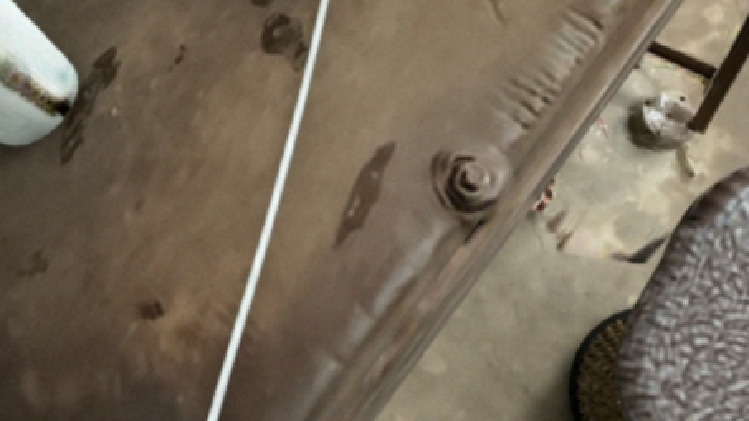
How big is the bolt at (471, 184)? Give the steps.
True size ≈ 1.6 cm
Opposite edges: (438, 184), (498, 184)
Apparent size = 498 − 438 = 60 px
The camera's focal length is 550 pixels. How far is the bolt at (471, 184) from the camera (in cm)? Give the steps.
Depth = focal length × true size ÷ apparent size = 550 × 1.6 ÷ 60 = 14.7 cm
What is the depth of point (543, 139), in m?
0.15
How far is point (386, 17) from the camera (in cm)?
17.4
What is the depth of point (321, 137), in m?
0.16
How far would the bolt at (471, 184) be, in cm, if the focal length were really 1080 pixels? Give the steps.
Depth = focal length × true size ÷ apparent size = 1080 × 1.6 ÷ 60 = 28.8 cm
